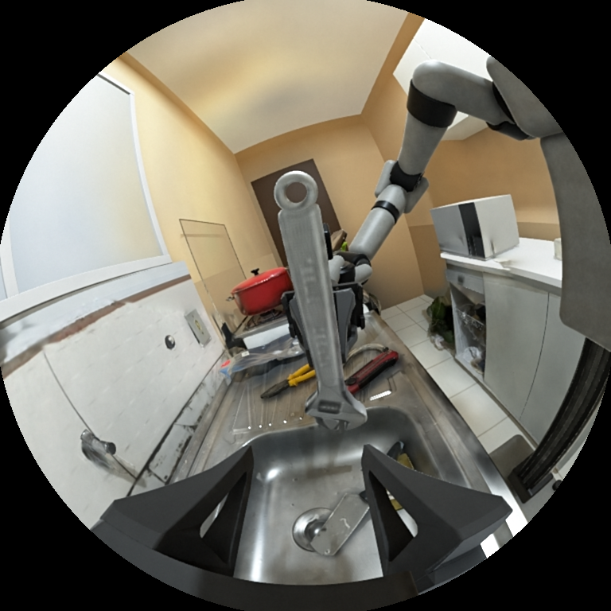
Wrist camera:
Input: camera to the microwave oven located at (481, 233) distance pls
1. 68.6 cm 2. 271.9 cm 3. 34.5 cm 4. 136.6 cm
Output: 1. 68.6 cm
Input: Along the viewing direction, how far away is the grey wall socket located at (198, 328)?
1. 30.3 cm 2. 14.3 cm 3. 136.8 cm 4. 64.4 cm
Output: 4. 64.4 cm
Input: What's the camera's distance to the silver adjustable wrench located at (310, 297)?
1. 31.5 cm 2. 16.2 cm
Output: 2. 16.2 cm
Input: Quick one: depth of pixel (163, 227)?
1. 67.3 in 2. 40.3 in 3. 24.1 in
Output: 3. 24.1 in
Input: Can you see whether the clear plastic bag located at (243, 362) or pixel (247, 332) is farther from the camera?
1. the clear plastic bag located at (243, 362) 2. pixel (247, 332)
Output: 2. pixel (247, 332)
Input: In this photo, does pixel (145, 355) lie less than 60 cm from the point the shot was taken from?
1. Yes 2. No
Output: 1. Yes
